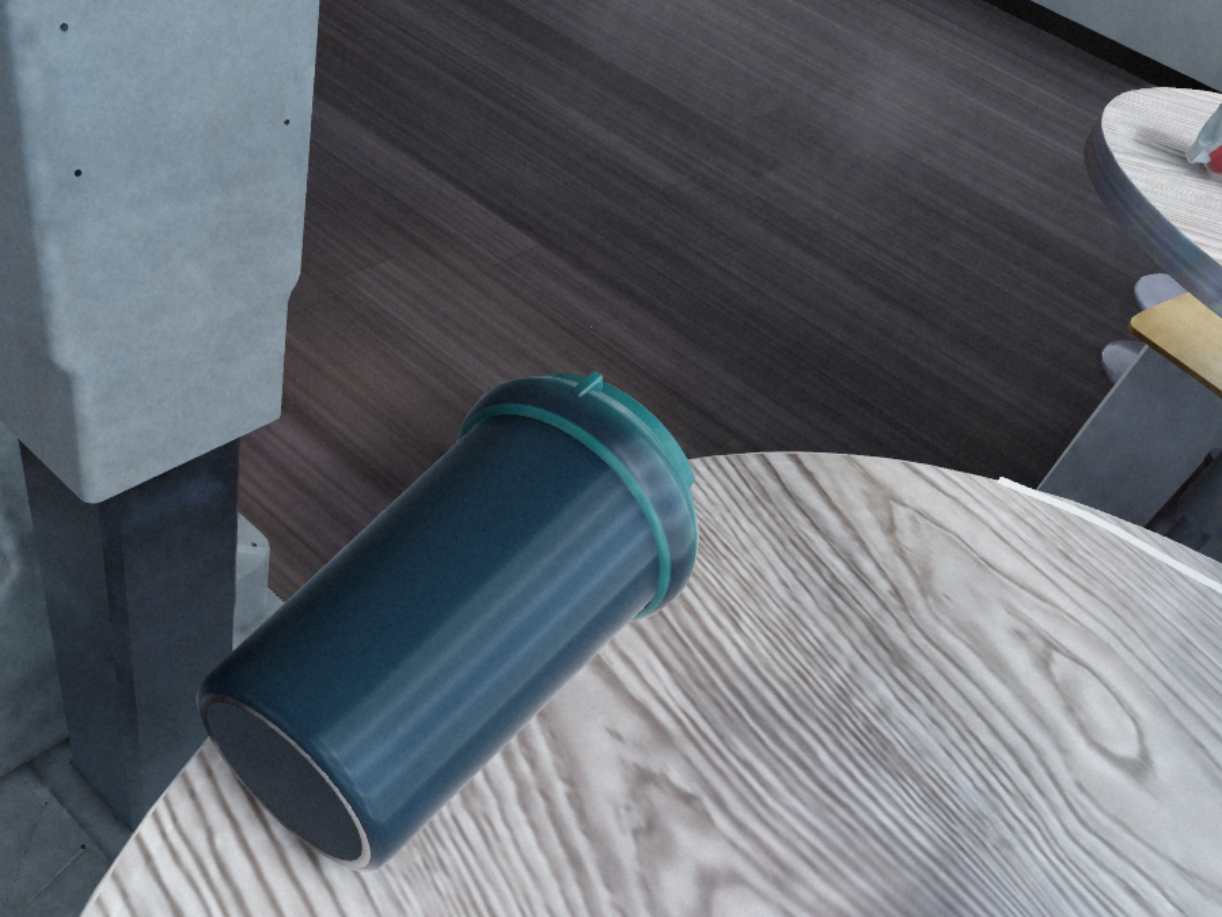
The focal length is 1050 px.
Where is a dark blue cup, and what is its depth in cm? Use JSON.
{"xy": [490, 628], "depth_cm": 26.1}
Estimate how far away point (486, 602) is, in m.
0.262
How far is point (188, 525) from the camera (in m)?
0.834
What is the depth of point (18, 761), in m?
1.107
